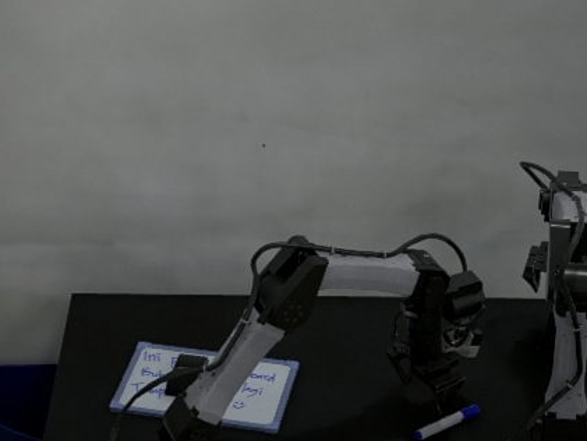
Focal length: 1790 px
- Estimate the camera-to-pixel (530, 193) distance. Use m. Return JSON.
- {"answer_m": 3.31}
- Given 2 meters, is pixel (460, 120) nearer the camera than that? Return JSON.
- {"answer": false}
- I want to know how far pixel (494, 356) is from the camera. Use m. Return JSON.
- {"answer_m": 3.27}
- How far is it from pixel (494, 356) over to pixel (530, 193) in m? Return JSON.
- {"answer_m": 0.31}
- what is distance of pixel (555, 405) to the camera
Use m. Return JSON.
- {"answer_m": 2.86}
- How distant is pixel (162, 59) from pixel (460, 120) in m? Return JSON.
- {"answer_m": 0.55}
